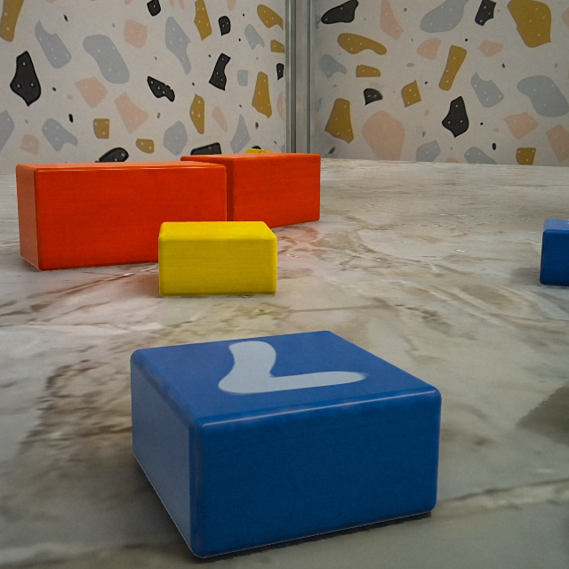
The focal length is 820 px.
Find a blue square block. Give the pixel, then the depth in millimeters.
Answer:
(316,445), 82 millimeters

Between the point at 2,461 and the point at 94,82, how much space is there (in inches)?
27.92

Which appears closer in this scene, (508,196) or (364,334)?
(364,334)

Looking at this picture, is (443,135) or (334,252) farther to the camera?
(443,135)

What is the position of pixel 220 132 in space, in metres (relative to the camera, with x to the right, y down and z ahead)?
(-0.073, -0.173, 0.927)

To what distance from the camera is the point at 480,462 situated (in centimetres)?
10.4

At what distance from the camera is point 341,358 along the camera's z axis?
0.319 feet

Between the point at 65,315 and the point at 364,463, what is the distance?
0.11 m

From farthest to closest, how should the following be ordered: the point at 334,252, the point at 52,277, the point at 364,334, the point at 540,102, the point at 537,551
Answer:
the point at 540,102 > the point at 334,252 > the point at 52,277 > the point at 364,334 > the point at 537,551

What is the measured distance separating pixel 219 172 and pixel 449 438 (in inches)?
6.14

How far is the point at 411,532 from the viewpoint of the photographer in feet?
0.28

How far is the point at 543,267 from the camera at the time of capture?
21.5 centimetres

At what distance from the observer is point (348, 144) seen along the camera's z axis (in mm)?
1028

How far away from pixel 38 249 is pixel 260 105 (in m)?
0.78

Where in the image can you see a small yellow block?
[204,260]

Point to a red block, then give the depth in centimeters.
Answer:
[120, 195], 23.7 centimeters

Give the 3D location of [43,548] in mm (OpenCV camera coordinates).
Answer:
(-24, 26, 82)

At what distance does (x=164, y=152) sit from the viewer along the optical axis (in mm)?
853

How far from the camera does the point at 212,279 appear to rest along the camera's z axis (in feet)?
0.65

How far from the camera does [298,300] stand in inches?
7.77
